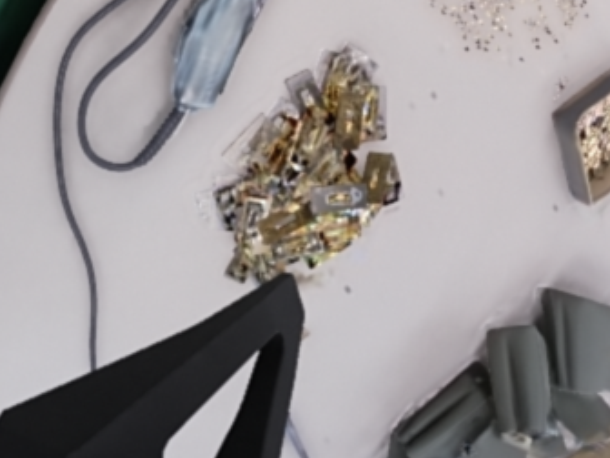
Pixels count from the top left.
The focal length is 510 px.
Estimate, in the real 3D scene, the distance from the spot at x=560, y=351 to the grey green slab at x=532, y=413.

9.4 centimeters

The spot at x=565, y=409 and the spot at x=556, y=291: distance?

16.5 centimeters

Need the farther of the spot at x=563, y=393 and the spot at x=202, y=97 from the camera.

the spot at x=563, y=393

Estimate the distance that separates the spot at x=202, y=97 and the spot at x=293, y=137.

9.2 centimeters

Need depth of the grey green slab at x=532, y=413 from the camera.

55.4 centimeters

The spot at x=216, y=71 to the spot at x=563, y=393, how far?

57.9 centimeters

